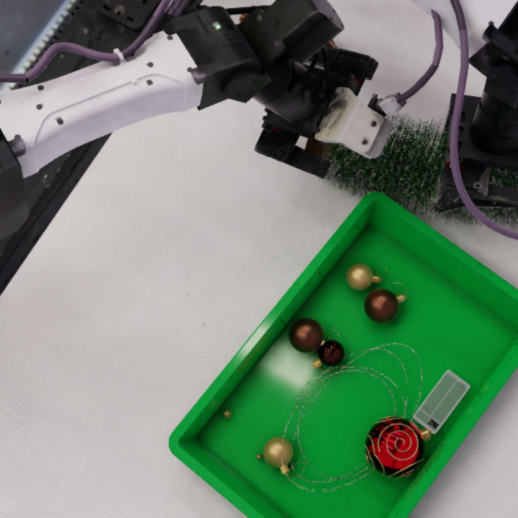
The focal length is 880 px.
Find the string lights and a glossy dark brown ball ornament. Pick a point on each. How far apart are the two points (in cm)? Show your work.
String lights: pixel (445, 393), depth ~ 97.7 cm
Glossy dark brown ball ornament: pixel (331, 350), depth ~ 98.1 cm
Difference across the image ~ 13.5 cm
Depth difference = 98.1 - 97.7 = 0.4 cm
Distance = sqrt(difference across the image**2 + depth difference**2) = sqrt(13.5**2 + 0.4**2) = 13.5 cm
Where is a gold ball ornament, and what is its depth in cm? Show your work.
Position in the image: (361, 277)
Edges: (348, 282), (371, 270)
Apparent size = sqrt((371 - 348)**2 + (282 - 270)**2) = 26 px
Actual size ~ 3.0 cm
Distance from the camera = focal length * actual size / apparent size = 880 * 3.0 / 26 = 101.5 cm
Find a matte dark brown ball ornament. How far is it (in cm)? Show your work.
Position in the image: (311, 336)
Edges: (294, 322), (319, 347)
Apparent size = sqrt((319 - 294)**2 + (347 - 322)**2) = 35 px
Actual size ~ 4.0 cm
Distance from the camera = focal length * actual size / apparent size = 880 * 4.0 / 35 = 100.6 cm
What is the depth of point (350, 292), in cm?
103.1
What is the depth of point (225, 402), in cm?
99.9
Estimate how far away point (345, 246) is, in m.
1.032
